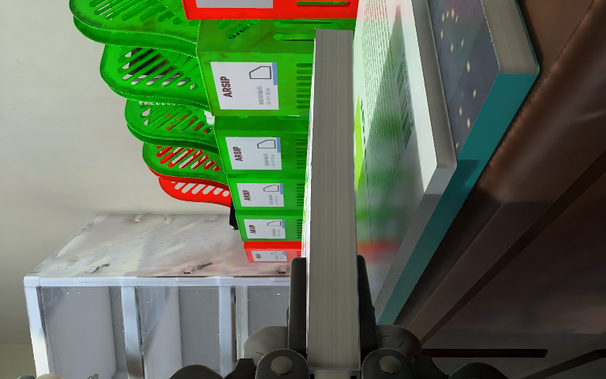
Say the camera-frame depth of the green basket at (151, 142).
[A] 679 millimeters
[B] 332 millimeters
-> A
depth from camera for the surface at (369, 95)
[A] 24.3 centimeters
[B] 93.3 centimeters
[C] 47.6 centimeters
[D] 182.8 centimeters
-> A
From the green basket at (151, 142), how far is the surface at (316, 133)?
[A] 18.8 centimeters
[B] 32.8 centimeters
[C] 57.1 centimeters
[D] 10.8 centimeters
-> C
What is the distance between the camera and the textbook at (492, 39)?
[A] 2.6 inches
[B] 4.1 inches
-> B
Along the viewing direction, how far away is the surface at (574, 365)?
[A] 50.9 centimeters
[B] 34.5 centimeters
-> A
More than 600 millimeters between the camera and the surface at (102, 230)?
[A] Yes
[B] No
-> A
